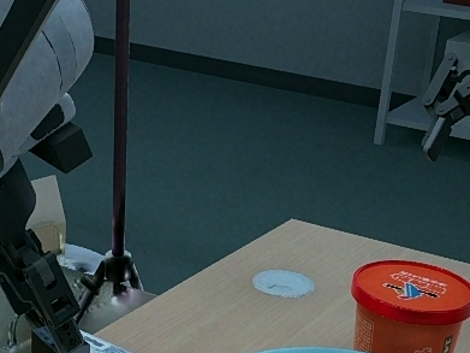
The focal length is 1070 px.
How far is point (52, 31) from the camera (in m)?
0.639
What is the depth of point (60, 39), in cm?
64.4
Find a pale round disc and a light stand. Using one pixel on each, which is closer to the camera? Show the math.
Pale round disc: at (263, 281), depth ~ 125.4 cm
Light stand: at (124, 266), depth ~ 214.6 cm
Depths: 125.4 < 214.6
Answer: pale round disc
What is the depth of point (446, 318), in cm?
95.3
